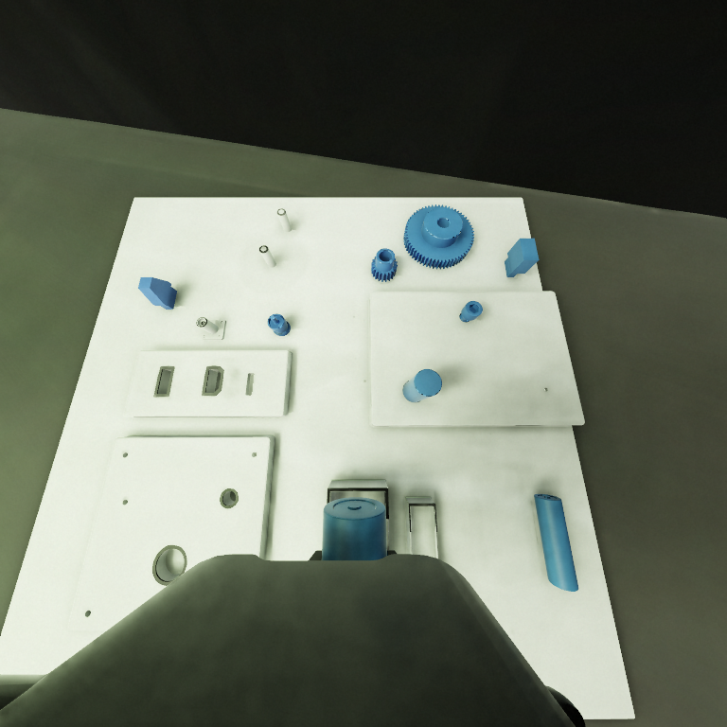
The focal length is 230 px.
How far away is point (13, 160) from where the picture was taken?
0.250 m

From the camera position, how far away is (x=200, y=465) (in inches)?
6.38

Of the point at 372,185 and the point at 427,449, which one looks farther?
the point at 372,185

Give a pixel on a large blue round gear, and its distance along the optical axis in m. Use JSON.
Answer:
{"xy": [444, 241], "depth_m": 0.198}

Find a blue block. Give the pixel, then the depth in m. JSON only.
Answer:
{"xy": [523, 253], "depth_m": 0.186}

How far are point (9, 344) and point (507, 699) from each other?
36.3 cm

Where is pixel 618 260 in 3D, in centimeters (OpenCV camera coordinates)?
(24.2, -9.7, 22.1)

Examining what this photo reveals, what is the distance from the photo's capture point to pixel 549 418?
16.5 centimetres

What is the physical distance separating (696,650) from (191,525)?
33.4cm

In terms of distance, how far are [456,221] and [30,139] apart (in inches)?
18.44

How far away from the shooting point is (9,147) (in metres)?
0.255

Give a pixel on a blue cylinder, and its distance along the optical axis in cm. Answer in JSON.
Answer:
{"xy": [431, 382], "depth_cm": 13.5}

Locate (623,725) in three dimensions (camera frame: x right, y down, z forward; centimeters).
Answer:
(15.6, 21.7, 14.0)

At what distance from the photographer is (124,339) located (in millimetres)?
194

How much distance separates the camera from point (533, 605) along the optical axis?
0.491 ft

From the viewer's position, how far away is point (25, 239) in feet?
0.739

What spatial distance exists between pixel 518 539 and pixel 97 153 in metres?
0.533

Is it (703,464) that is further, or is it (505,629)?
(703,464)

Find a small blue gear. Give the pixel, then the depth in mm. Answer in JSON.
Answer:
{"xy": [383, 263], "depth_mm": 189}

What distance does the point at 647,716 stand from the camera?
0.141 meters

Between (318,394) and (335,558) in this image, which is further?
(318,394)
